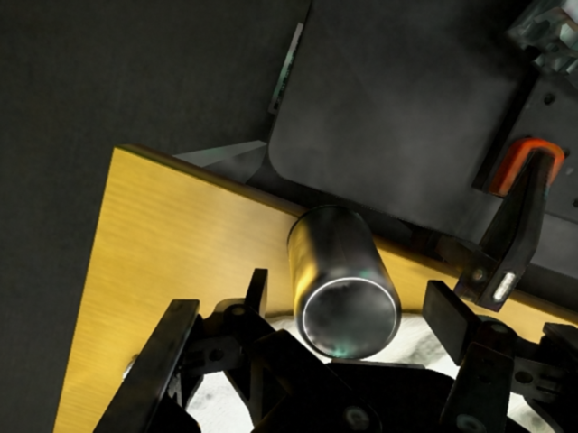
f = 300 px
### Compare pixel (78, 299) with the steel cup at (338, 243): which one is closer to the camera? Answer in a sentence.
The nearer to the camera, of pixel (78, 299) and the steel cup at (338, 243), is the steel cup at (338, 243).

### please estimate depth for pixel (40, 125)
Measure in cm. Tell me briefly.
The camera sees pixel (40, 125) at a depth of 93.3 cm.

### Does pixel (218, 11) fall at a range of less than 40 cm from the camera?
no

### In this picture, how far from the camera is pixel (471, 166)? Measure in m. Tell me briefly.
Along the camera's viewing axis, pixel (471, 166) is 0.204 m out.

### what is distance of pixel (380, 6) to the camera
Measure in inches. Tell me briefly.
From the lens, pixel (380, 6) is about 7.1 in away.

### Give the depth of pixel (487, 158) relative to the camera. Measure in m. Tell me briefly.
Pixel (487, 158) has a depth from the camera of 0.199 m.

